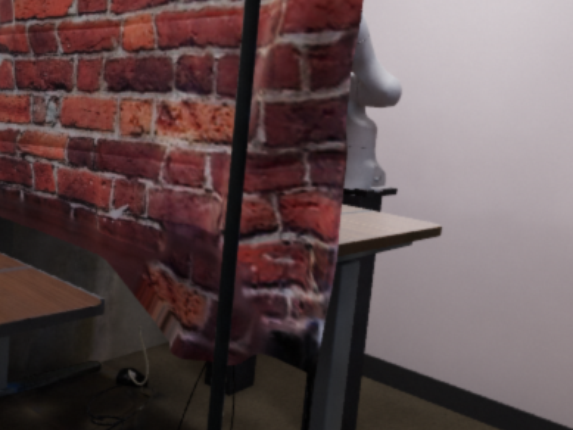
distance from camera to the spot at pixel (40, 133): 121 centimeters.
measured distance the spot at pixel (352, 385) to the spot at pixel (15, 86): 143 centimeters.
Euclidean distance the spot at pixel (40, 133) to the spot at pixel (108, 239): 30 centimeters.
